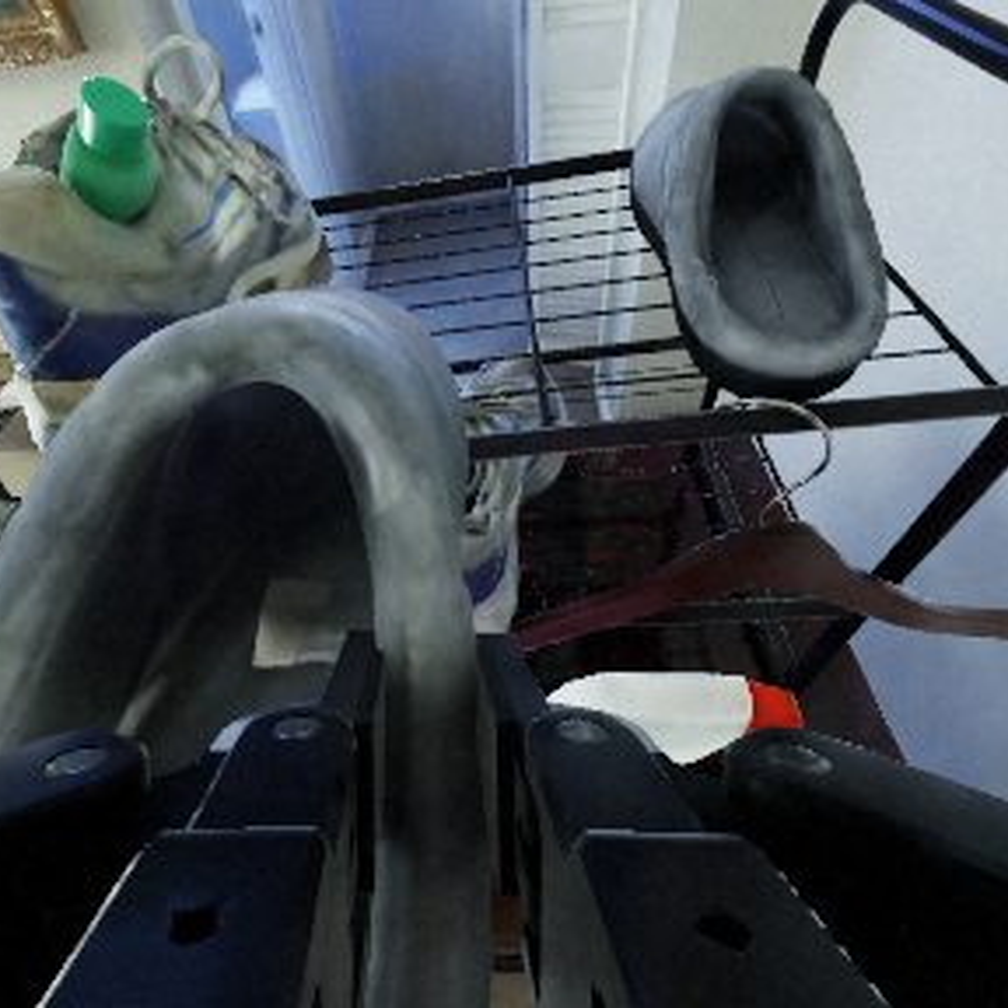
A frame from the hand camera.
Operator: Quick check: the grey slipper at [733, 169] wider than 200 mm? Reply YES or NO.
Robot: NO.
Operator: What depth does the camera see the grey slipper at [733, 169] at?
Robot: 361 mm.
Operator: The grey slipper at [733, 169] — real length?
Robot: 161 mm.
